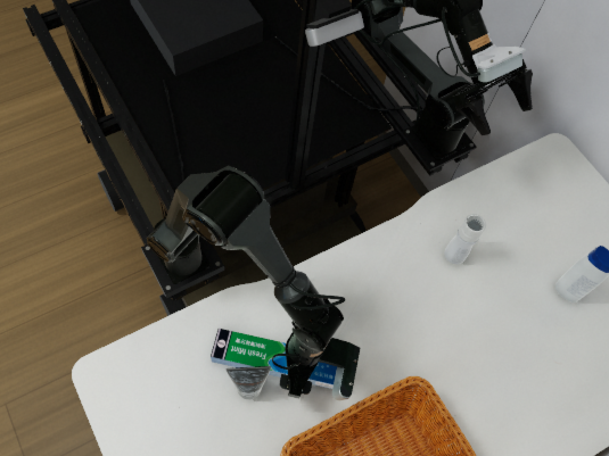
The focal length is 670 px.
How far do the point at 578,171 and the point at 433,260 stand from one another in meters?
0.425

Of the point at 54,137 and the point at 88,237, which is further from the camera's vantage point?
the point at 54,137

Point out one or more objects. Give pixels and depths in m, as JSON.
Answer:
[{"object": "dark gray squeeze tube", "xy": [248, 379], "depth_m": 1.150}, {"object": "white shampoo bottle", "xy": [576, 289], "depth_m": 1.327}]

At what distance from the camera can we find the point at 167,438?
1185 mm

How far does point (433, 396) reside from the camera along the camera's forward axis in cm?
116.9

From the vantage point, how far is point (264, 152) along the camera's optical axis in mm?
1464

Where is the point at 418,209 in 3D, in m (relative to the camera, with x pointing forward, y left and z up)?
(1.445, -0.245, 0.039)

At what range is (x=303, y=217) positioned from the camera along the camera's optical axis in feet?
6.508

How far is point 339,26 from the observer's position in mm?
946

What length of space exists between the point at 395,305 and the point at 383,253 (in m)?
0.116

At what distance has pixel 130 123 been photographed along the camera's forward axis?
1449mm

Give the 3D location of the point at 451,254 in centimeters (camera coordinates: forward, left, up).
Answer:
(136.4, -29.7, -5.3)

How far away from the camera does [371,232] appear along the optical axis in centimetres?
141.0

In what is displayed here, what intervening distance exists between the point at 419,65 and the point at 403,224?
0.332 m

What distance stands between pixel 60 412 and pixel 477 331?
1.240 m

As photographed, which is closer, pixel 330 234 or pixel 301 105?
pixel 301 105

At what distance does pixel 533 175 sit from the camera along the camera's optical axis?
151.0 centimetres

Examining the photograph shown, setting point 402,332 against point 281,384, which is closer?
point 281,384
